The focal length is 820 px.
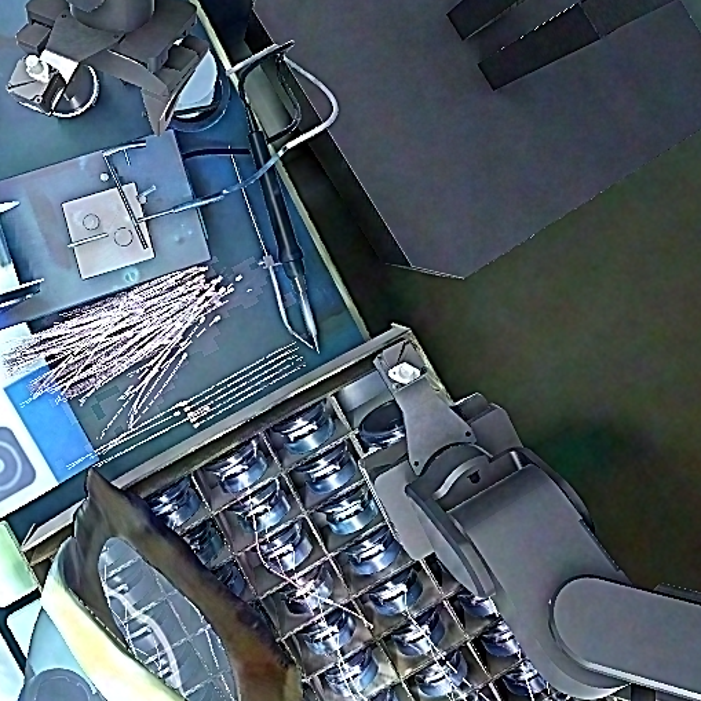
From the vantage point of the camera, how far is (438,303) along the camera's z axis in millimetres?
1604

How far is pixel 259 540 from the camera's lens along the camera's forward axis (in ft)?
2.479

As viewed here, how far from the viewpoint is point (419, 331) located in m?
1.604

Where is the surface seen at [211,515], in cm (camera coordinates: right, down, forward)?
(-12.5, 14.3, 74.4)

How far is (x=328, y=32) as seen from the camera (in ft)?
4.103

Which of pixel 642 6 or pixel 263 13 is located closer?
pixel 642 6

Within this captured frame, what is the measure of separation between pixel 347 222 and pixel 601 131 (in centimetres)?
46.5

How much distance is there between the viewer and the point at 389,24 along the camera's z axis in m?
1.267

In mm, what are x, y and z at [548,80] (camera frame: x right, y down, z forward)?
(317, -436, 1327)

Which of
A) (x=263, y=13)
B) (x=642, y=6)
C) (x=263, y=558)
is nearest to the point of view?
(x=263, y=558)

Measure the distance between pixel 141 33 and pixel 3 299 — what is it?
282mm

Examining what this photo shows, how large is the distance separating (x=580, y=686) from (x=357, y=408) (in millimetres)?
385

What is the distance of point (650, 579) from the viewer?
175.3cm

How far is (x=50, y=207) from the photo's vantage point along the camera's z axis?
26.25 inches

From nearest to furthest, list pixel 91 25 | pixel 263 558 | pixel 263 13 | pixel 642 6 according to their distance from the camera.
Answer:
1. pixel 91 25
2. pixel 263 558
3. pixel 642 6
4. pixel 263 13

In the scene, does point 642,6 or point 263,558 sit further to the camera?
point 642,6

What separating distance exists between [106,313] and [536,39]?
0.705 metres

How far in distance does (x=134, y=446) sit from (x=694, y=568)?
1.332 metres

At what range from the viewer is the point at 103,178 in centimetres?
66.0

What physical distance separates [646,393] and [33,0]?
4.776 feet

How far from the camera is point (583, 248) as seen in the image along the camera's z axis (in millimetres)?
1641

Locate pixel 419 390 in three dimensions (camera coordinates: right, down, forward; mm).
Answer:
(43, 24, 565)
